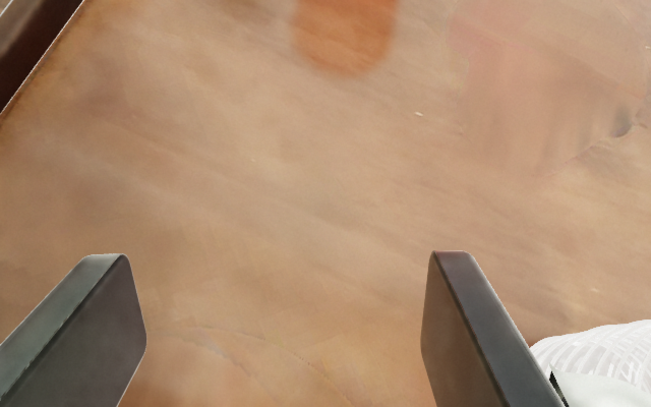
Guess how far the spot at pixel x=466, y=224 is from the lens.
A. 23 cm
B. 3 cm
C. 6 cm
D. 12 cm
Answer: A. 23 cm
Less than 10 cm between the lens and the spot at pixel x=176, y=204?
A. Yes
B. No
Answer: B. No
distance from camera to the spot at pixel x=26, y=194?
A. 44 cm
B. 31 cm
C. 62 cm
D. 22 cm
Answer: D. 22 cm
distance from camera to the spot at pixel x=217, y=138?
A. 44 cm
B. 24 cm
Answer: B. 24 cm
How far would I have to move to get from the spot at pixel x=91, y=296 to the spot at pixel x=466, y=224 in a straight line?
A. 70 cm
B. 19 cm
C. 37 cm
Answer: B. 19 cm
